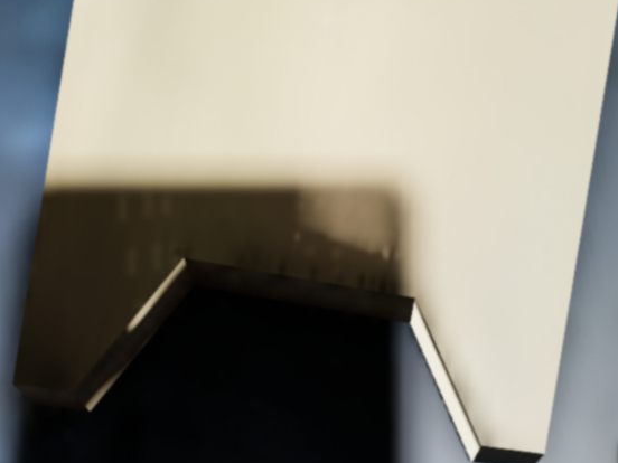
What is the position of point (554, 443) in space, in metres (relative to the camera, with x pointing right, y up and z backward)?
(0.028, -0.024, -0.137)

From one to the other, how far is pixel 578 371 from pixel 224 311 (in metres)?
0.04

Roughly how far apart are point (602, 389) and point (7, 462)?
68 mm

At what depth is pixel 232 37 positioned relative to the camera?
0.478 feet

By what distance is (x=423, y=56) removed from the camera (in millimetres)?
144

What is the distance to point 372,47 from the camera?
145 mm

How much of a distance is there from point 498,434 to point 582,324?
2.2 cm

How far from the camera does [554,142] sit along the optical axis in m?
0.14

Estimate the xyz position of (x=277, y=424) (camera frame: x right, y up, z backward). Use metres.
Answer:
(-0.004, -0.022, -0.139)

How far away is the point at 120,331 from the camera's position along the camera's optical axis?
133 millimetres

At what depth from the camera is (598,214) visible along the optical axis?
14.7cm

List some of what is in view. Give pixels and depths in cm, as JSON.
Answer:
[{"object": "pale wooden side panel", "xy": [376, 100], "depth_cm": 14.2}]

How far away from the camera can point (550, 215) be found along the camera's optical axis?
0.448ft

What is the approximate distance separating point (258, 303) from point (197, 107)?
2.4cm

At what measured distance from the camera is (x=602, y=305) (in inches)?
5.64
